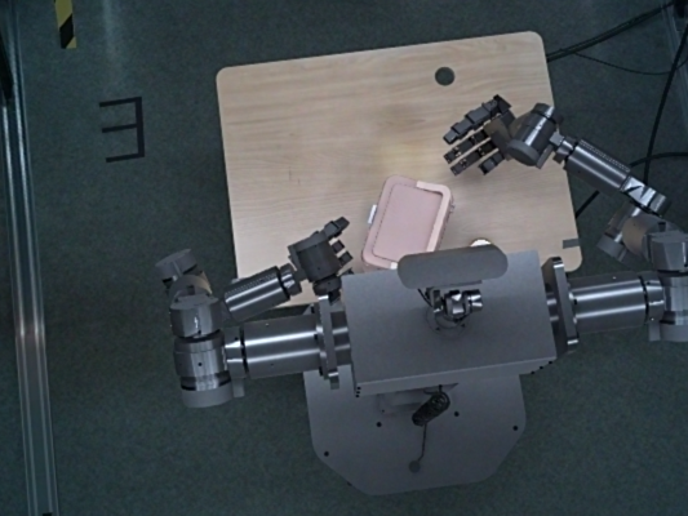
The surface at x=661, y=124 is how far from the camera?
~3.07 meters
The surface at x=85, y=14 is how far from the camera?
~3.14 meters
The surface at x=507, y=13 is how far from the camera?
~3.15 meters
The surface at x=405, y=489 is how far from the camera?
~2.45 meters
